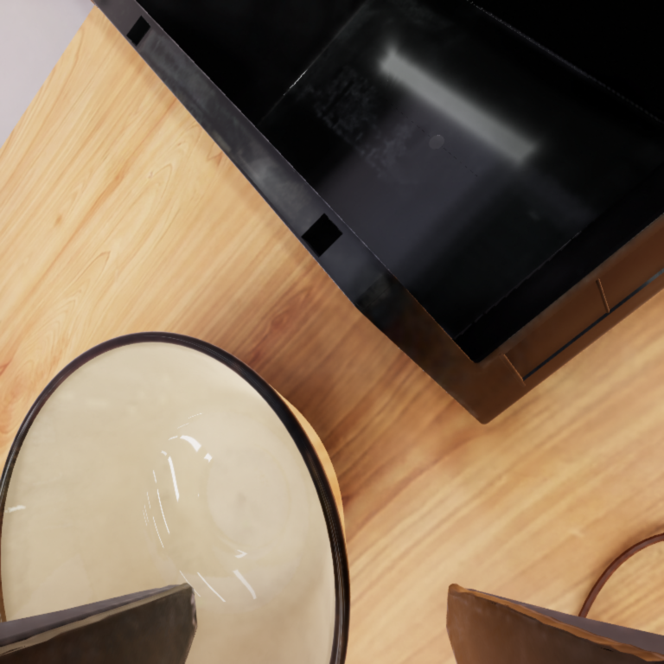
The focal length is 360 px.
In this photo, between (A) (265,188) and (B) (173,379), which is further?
(B) (173,379)

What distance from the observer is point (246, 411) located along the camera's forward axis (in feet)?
0.50

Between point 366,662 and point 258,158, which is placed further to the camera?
point 366,662

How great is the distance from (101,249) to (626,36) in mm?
254

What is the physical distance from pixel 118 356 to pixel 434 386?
0.11 metres

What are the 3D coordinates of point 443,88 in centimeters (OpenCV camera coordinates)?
(4.6, -9.9, 14.8)

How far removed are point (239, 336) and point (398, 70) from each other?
13.7cm

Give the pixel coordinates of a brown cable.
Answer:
(585, 609)

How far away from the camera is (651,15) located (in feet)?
0.33

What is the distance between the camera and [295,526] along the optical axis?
143mm

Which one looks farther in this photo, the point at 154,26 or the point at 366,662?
the point at 366,662

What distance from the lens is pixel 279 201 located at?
81 millimetres

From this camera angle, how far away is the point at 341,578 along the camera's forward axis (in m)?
0.08

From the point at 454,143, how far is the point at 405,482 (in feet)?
0.44

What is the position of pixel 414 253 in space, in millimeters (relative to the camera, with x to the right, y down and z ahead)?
(33, -31, 145)

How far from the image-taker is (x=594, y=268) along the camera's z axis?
8.7 centimetres

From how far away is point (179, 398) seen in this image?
15.1 centimetres

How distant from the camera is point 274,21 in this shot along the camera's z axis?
0.15 meters
